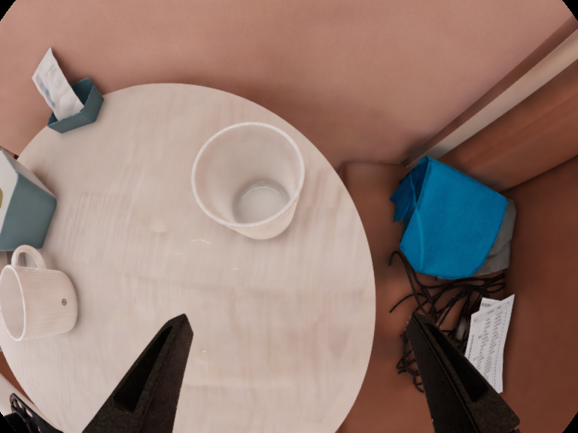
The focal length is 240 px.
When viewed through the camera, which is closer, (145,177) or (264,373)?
(264,373)

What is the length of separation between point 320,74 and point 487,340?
0.716 m

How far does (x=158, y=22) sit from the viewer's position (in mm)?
190

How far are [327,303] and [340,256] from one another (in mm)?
49

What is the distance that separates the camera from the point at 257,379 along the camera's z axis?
20.7cm

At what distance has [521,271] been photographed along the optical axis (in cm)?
42.6

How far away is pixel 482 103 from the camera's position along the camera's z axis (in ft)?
0.936

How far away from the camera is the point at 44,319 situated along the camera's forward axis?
0.499ft

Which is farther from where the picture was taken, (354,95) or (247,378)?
(354,95)

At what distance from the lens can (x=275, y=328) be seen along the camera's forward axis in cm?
22.0

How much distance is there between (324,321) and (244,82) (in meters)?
0.337

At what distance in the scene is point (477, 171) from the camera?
414 mm

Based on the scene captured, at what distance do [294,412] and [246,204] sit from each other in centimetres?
23.1

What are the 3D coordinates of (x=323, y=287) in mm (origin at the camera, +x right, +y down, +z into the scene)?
(34, 70, 229)

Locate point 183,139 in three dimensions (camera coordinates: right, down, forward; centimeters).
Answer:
(-12.9, -9.4, 26.4)

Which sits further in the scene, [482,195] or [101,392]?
[482,195]

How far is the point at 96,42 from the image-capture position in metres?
0.185

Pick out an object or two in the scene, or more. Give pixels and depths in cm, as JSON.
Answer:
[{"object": "small blue grey caddy", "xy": [80, 118], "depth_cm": 25.2}, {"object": "black cables", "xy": [485, 295], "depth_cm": 48.5}, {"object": "blue cloth bag", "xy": [441, 217], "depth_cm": 43.3}, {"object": "blue grey tissue box", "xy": [37, 200], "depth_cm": 20.3}, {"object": "white cup without handle", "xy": [239, 171], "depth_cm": 21.0}, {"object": "white packet", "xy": [53, 91], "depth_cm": 20.6}]
